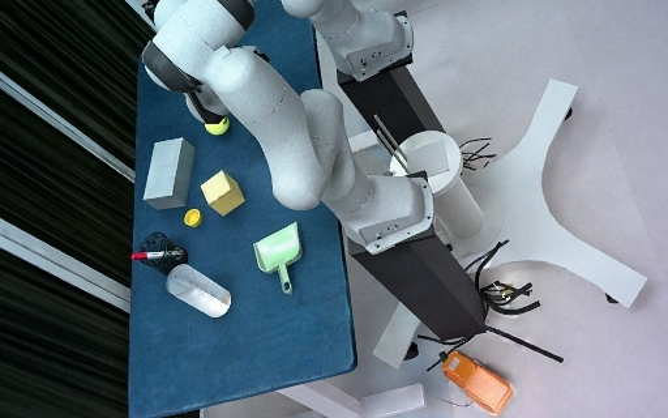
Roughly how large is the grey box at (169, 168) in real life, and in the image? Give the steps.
Actual size ≈ 19.6 cm
Edge pixels: (163, 208), (175, 138)
Size in the image = √((175 − 163)² + (208 − 138)²) = 71 px
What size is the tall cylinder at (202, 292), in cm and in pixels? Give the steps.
Actual size ≈ 17.3 cm
Edge pixels: (169, 273), (228, 308)
Size in the image = √((228 − 169)² + (308 − 273)²) = 69 px
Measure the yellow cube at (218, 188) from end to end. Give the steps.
Actual size ≈ 9.7 cm
Edge pixels: (211, 177), (233, 208)
Size in the image = √((233 − 211)² + (208 − 177)²) = 38 px
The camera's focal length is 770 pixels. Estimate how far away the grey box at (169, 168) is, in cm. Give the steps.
Depth = focal length × actual size ÷ size in the image = 770 × 19.6 ÷ 71 = 212.6 cm
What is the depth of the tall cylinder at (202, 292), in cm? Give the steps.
Depth = focal length × actual size ÷ size in the image = 770 × 17.3 ÷ 69 = 193.1 cm
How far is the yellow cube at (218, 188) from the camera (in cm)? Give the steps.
Depth = focal length × actual size ÷ size in the image = 770 × 9.7 ÷ 38 = 196.6 cm
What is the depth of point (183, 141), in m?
2.119
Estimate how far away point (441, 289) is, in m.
2.025
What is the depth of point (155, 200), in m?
2.077
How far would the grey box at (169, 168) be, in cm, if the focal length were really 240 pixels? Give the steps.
Depth = focal length × actual size ÷ size in the image = 240 × 19.6 ÷ 71 = 66.3 cm
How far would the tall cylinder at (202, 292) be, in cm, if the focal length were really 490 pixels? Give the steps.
Depth = focal length × actual size ÷ size in the image = 490 × 17.3 ÷ 69 = 122.9 cm
